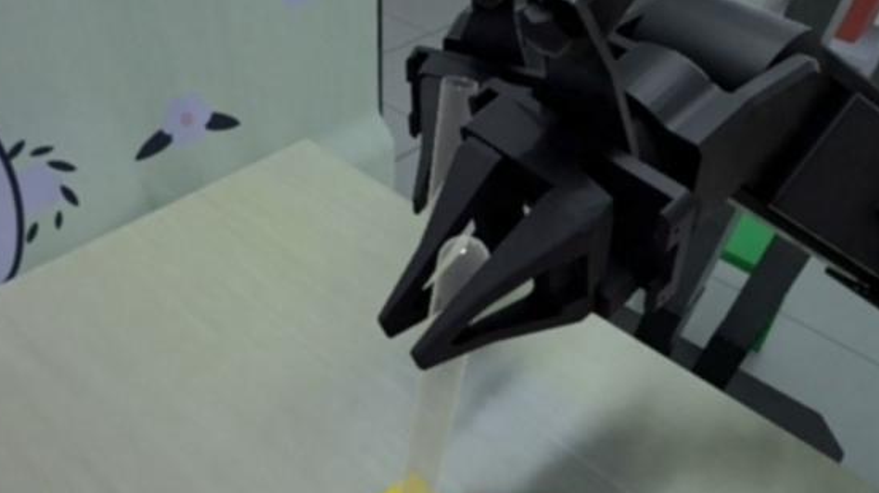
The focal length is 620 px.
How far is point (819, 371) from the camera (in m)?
1.599
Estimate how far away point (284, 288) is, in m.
0.667
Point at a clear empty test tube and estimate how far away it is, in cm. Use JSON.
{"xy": [438, 417], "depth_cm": 28.6}
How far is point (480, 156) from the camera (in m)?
0.232
